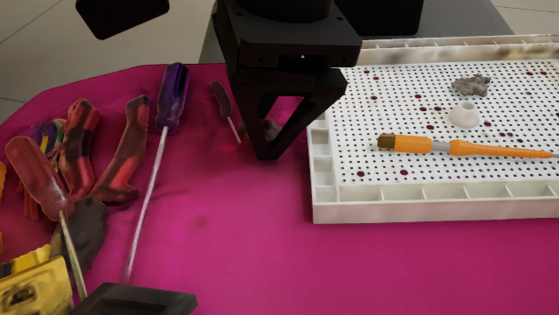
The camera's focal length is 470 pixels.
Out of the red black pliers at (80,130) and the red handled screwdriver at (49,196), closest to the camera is the red handled screwdriver.
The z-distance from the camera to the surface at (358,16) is 0.646m.
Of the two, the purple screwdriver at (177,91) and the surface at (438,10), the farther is the surface at (438,10).
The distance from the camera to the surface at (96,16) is 0.232m.
